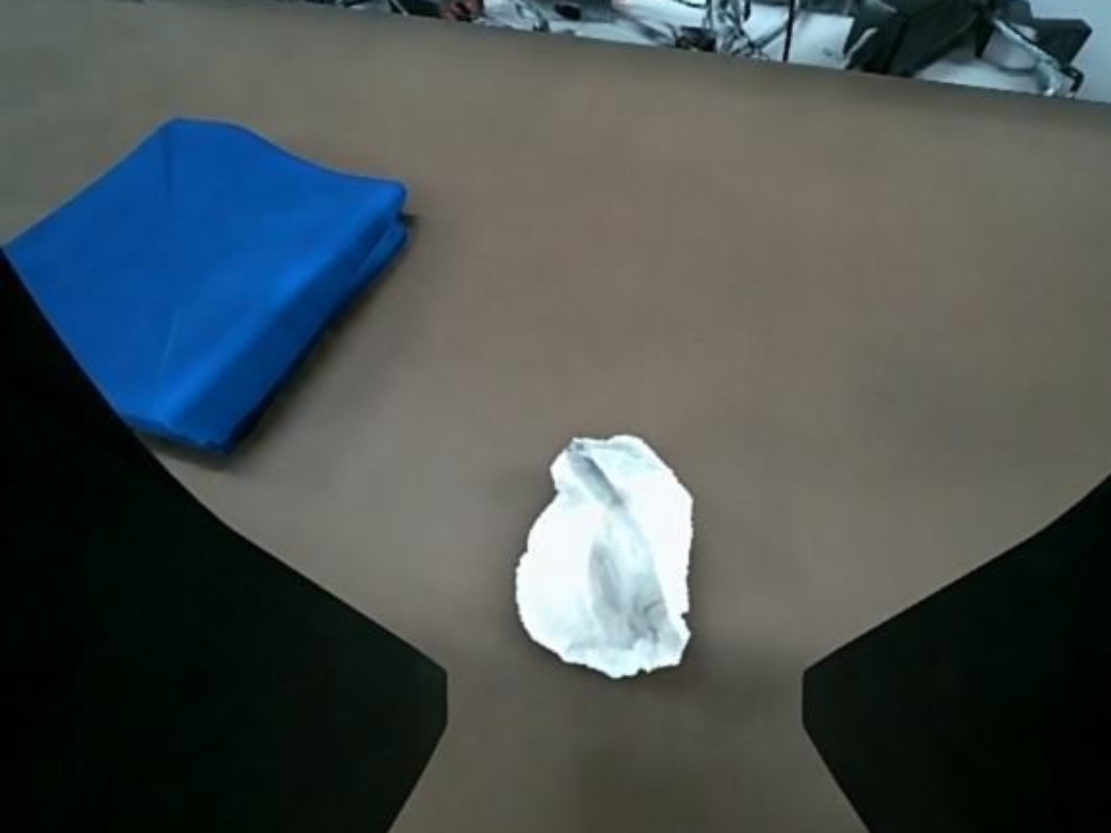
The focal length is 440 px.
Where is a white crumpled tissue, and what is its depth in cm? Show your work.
Pixel: (593, 534)
Opposite edges: (602, 669), (606, 439)
Size in pixels = √((606 − 602)² + (669 − 439)²) = 230 px
Real size ≈ 7.8 cm
Distance from the camera = focal length × real size / size in pixels = 440 × 7.8 / 230 = 14.9 cm
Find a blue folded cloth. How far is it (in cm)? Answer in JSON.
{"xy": [167, 267], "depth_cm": 22.5}
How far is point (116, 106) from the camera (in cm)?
34.4
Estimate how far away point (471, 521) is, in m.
0.189
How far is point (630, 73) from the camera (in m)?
0.371
